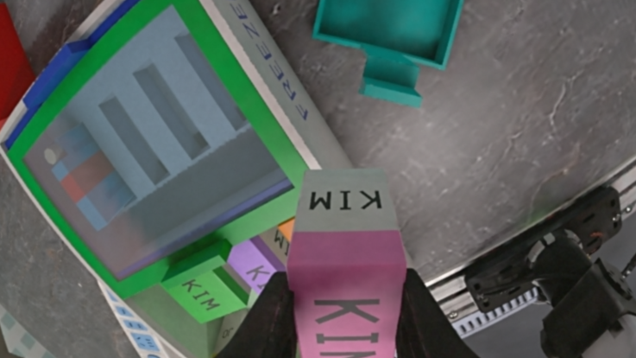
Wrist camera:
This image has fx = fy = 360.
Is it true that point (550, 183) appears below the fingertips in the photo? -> No.
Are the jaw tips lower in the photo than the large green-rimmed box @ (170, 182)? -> Yes.
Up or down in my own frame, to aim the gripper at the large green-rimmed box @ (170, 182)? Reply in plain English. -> For pointing at the large green-rimmed box @ (170, 182), the required vertical shift in the end effector's frame is down.
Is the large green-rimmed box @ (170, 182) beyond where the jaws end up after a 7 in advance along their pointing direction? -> No.
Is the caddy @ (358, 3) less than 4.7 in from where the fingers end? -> No.
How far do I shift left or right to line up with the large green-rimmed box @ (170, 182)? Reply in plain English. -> Compared with the fingertips, the large green-rimmed box @ (170, 182) sits off to the side by 4.4 in to the left.
